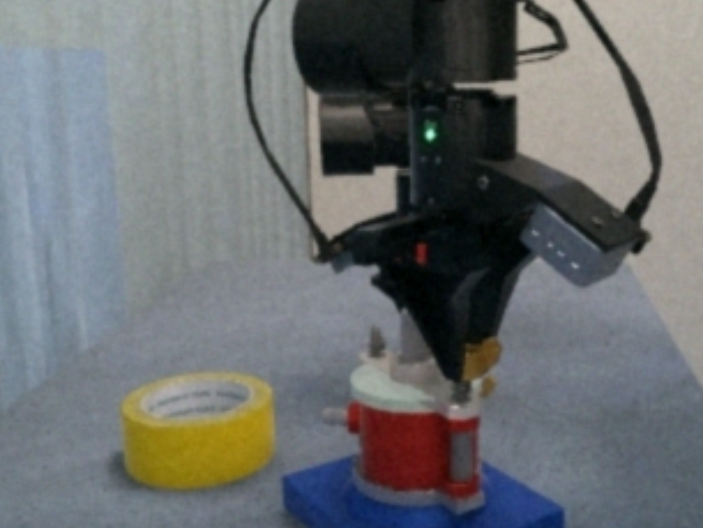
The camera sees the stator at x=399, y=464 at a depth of 524 mm.
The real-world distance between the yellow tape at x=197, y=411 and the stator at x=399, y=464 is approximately 246 mm.
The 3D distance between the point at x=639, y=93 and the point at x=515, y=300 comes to 657 mm.
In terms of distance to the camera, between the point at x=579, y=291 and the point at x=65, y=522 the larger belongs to the point at x=579, y=291.
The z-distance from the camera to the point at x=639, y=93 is 428 mm.
